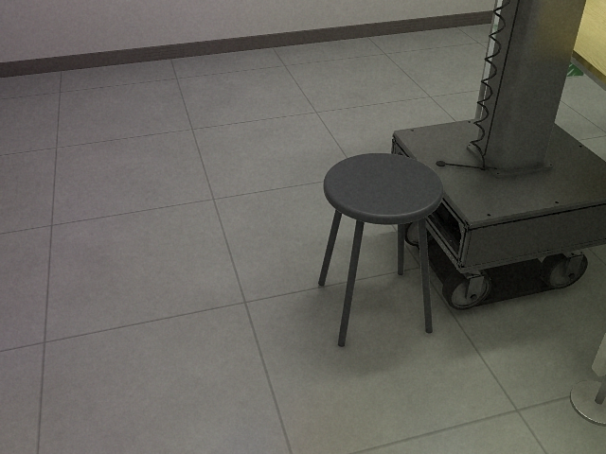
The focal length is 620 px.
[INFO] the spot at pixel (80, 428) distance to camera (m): 1.59
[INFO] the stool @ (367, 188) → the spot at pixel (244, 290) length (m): 0.60
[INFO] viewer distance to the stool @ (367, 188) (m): 1.64
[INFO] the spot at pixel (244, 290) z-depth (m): 2.00
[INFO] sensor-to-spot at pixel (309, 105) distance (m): 3.08
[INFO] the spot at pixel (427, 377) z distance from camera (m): 1.72
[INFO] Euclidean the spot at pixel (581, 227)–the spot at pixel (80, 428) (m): 1.44
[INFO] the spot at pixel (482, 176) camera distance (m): 1.76
